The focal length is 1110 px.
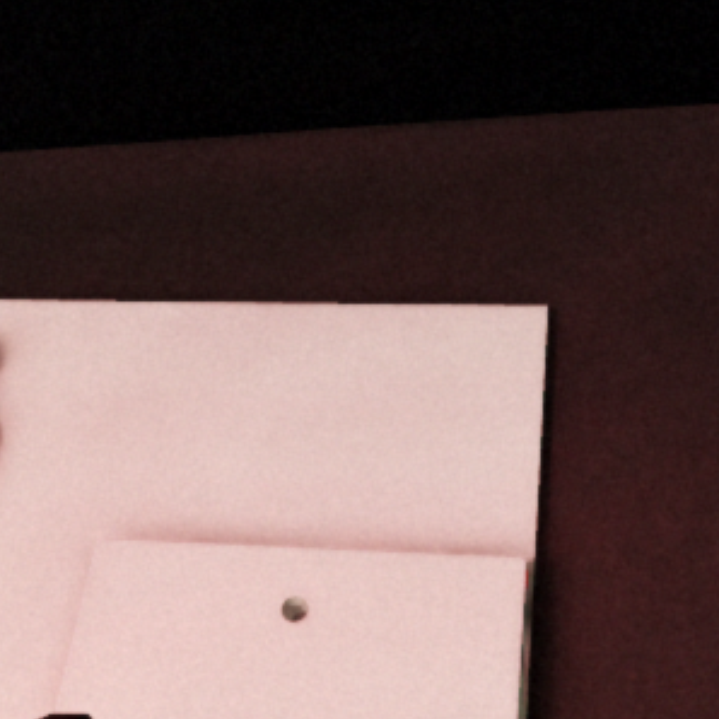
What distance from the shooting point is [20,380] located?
451 millimetres

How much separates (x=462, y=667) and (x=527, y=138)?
245mm

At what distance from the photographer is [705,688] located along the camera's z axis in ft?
1.141

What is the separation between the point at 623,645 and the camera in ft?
1.180

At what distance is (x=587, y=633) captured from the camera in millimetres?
364

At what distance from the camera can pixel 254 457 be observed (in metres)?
0.415

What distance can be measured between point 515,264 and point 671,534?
0.132 m

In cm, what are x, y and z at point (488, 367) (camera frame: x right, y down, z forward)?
(4.9, 0.4, 42.1)

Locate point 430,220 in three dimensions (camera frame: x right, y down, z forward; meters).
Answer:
(0.030, -0.057, 0.474)

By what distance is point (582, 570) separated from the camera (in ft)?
1.236

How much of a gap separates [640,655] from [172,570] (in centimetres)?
16.0

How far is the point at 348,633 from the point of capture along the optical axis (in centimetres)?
35.6

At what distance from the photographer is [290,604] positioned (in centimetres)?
37.0

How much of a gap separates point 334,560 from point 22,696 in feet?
0.384

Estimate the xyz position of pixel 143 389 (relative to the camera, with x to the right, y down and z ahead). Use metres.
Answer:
(-0.084, 0.012, 0.439)

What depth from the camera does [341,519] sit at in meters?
0.394

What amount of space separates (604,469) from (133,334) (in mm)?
194
